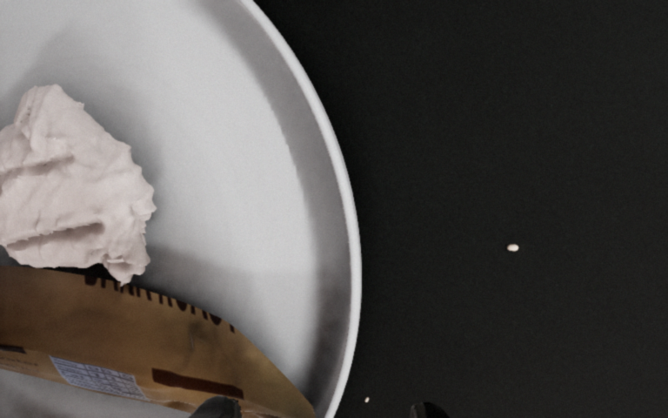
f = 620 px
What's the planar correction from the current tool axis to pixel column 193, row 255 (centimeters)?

left by 4.0 centimetres and down by 1.5 centimetres

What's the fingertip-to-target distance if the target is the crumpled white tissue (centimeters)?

approximately 11.1 centimetres

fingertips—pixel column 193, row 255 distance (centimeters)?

approximately 10.0 centimetres

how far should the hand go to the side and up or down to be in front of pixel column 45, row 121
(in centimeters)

left by 7.6 centimetres and up by 2.5 centimetres

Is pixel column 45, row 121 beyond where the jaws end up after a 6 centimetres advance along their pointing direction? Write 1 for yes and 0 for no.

1

